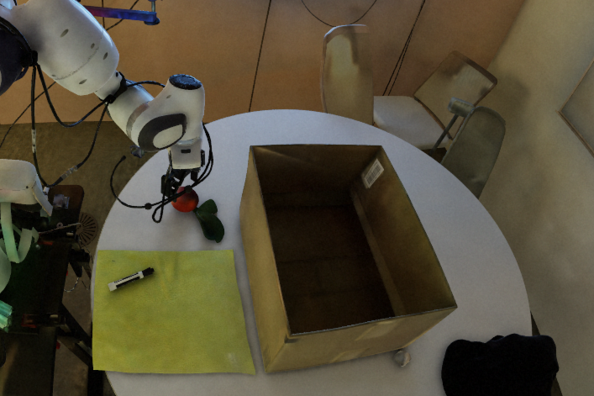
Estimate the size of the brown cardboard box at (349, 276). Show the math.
Actual size ≈ 51.9 cm
Opposite edges: (327, 143), (363, 356)
Size in the image = √((363 - 327)² + (356 - 143)²) = 216 px
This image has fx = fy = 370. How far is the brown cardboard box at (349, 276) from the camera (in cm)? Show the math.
Depth = focal length × actual size / size in the image = 370 × 51.9 / 216 = 88.9 cm
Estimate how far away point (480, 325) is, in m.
0.95
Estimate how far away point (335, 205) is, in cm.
111.6
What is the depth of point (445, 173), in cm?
135.9
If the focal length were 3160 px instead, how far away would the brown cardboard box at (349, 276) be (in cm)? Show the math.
Depth = focal length × actual size / size in the image = 3160 × 51.9 / 216 = 759.3 cm
